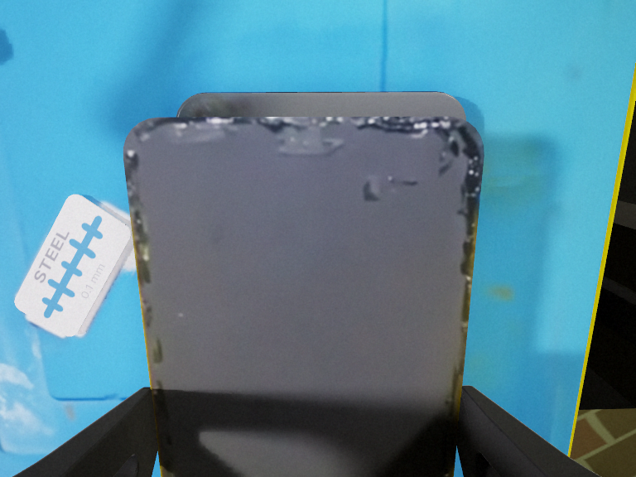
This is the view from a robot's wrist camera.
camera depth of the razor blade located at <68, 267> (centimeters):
12.6
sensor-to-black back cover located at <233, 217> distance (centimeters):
9.2
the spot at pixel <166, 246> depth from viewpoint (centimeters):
9.3
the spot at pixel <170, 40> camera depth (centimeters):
11.3
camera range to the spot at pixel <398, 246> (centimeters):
9.4
